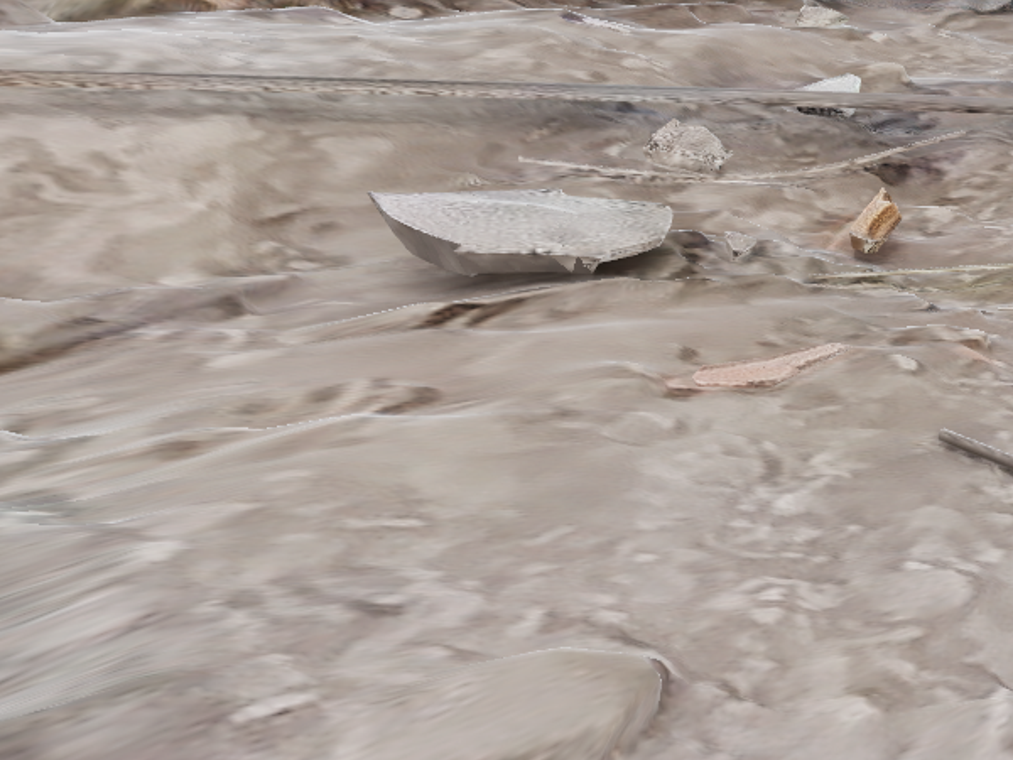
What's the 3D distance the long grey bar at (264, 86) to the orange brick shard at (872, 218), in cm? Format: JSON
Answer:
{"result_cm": 44.5}
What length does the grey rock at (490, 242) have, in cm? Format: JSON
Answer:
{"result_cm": 17.6}
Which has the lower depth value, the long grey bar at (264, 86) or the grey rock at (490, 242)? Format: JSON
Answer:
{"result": "grey rock"}
